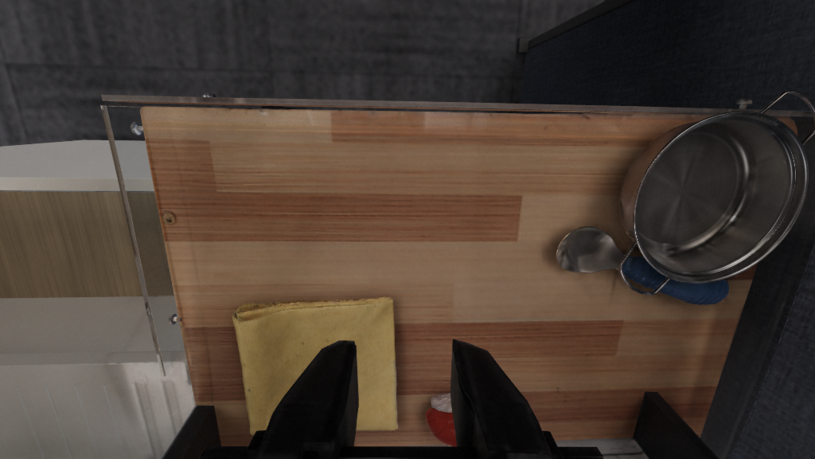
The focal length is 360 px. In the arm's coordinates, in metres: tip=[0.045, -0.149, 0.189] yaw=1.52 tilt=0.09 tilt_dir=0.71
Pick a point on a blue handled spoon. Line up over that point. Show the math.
Blue handled spoon: pixel (585, 246)
Spot straight below the gripper: (395, 256)
Offset right in the picture: about 0.126 m
Offset up in the picture: about 0.005 m
Picture right, in the arm's axes = (cos(yaw), sin(yaw)) = (cos(1.52), sin(1.52)) = (0.051, 0.999)
Picture up, in the arm's axes = (-sin(yaw), cos(yaw)) = (-0.999, 0.051)
Move = offset right * picture right + offset up * picture up = 0.126 * (0.051, 0.999) + 0.005 * (-0.999, 0.051) = (0.001, 0.126) m
Goal = tip + move = (0.045, -0.149) + (0.001, 0.126) = (0.046, -0.023) m
Distance to move = sqrt(0.001^2 + 0.126^2) = 0.126 m
Lined up before the move (within 0.02 m)? 0.126 >= 0.02, so no
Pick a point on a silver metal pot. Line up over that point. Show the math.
Silver metal pot: pixel (714, 209)
Spot straight below the gripper: (395, 256)
Offset right in the picture: about 0.209 m
Offset up in the picture: about 0.030 m
Picture right, in the arm's axes = (cos(yaw), sin(yaw)) = (cos(1.52), sin(1.52)) = (0.051, 0.999)
Picture up, in the arm's axes = (-sin(yaw), cos(yaw)) = (-0.999, 0.051)
Move = offset right * picture right + offset up * picture up = 0.209 * (0.051, 0.999) + 0.030 * (-0.999, 0.051) = (-0.019, 0.210) m
Goal = tip + move = (0.045, -0.149) + (-0.019, 0.210) = (0.026, 0.061) m
Distance to move = sqrt((-0.019)^2 + 0.210^2) = 0.211 m
Lined up before the move (within 0.02 m)? 0.211 >= 0.02, so no
